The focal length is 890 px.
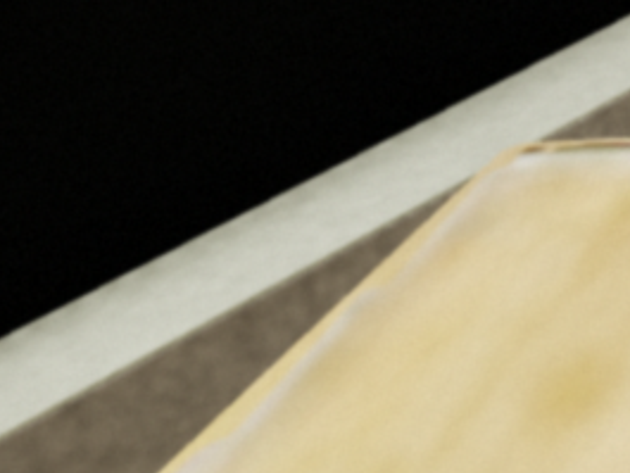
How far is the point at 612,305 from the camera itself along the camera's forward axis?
0.878 ft

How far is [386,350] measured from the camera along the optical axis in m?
0.289

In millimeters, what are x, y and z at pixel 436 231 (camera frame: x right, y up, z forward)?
(49, 1, 356)

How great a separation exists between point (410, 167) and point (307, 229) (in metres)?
0.076

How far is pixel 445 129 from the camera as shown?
557 millimetres

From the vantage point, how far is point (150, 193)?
21.40 inches

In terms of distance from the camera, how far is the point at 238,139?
1.841 feet

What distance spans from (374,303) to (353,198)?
0.625 ft

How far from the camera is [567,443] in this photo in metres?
0.219

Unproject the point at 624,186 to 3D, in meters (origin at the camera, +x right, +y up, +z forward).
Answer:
(0.119, 0.019, 0.336)

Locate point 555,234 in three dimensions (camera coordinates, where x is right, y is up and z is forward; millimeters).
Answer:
(88, 1, 321)

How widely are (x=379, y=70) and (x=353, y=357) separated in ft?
1.110

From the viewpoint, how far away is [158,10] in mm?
523

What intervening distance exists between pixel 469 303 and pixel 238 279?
185 millimetres

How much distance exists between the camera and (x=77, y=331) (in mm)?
468

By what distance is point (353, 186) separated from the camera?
0.522 metres

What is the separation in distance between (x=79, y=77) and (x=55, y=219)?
82 millimetres
